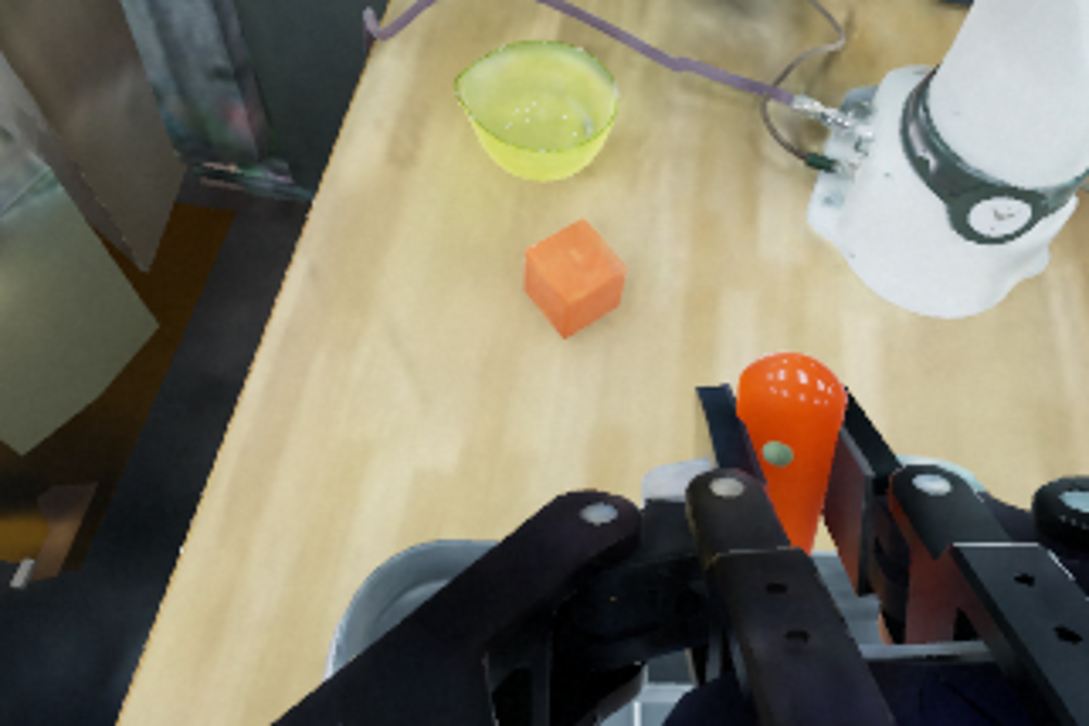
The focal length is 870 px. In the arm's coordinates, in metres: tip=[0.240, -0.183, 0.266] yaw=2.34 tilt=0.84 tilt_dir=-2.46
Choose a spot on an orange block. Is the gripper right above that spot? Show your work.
Orange block: at (564, 262)
Going straight down, the gripper lands at: (608, 674)
Gap right in the picture ≈ -0.021 m
Gap up in the picture ≈ 0.254 m
Picture right, in the arm's axes = (cos(yaw), sin(yaw)) = (cos(2.34), sin(2.34)) = (-0.696, 0.718)
Picture up, in the arm's axes = (-sin(yaw), cos(yaw)) = (-0.718, -0.696)
Move = gap right × picture right + gap up × picture up = -0.021 × (-0.696, 0.718) + 0.254 × (-0.718, -0.696) = (-0.168, -0.192) m
New position = tip + move = (0.240, -0.183) + (-0.168, -0.192) = (0.072, -0.375) m
Length of the move = √((-0.168)² + (-0.192)²) = 0.255 m
Lined up (within 0.02 m)? 0.255 ≥ 0.02, so no
